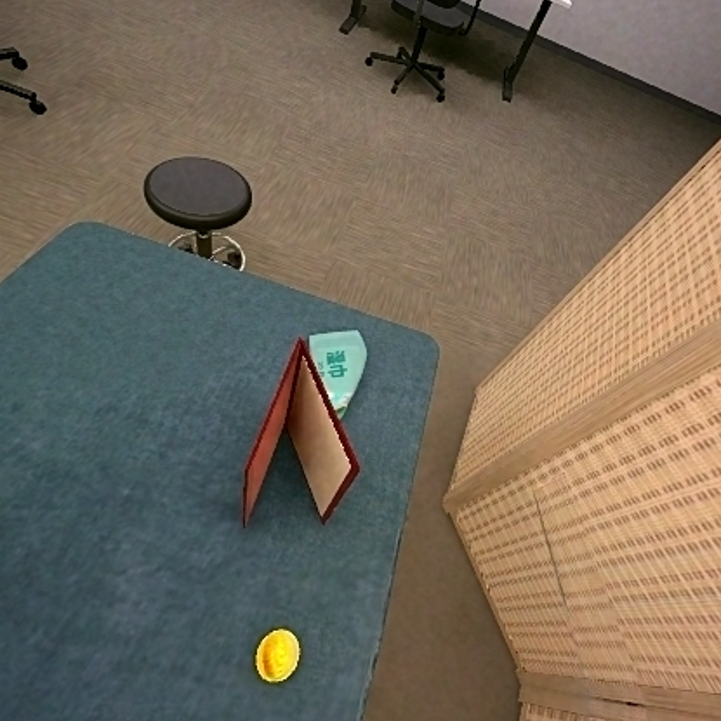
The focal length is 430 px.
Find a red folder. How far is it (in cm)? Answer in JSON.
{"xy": [306, 414], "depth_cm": 52.6}
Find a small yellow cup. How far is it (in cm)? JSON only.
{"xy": [284, 659], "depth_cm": 50.3}
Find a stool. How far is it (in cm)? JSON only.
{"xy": [183, 198], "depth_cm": 123.5}
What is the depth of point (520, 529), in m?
1.08
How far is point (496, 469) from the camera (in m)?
1.13
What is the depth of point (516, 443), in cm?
108.9
